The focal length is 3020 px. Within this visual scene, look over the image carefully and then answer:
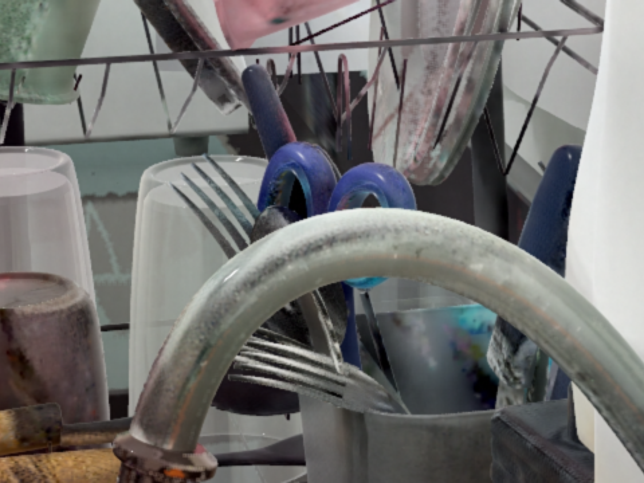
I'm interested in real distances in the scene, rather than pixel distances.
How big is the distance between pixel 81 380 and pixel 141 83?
665mm

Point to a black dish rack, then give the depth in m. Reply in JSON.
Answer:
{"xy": [483, 138], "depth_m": 1.336}

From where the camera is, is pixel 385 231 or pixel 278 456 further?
pixel 278 456

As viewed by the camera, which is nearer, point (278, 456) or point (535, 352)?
point (535, 352)

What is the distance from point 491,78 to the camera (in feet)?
3.665

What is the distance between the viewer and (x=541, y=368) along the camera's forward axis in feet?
3.291

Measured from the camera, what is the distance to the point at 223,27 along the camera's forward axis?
41.82 inches

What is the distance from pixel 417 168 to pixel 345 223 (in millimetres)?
522

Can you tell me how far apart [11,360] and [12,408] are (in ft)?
0.061

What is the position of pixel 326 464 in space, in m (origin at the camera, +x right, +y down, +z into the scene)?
(0.002, 0.077, 1.033)

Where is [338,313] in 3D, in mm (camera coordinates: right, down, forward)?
(6, 24, 1025)

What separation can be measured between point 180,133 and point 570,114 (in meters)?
0.583

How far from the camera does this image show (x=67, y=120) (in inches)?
70.53

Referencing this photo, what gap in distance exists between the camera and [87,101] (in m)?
1.791

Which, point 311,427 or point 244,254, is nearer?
point 244,254

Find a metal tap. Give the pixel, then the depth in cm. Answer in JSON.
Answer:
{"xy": [179, 452], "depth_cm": 67.8}

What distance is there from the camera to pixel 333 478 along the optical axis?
1.025 meters

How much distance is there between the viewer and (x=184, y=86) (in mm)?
1799

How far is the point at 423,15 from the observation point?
1243 millimetres
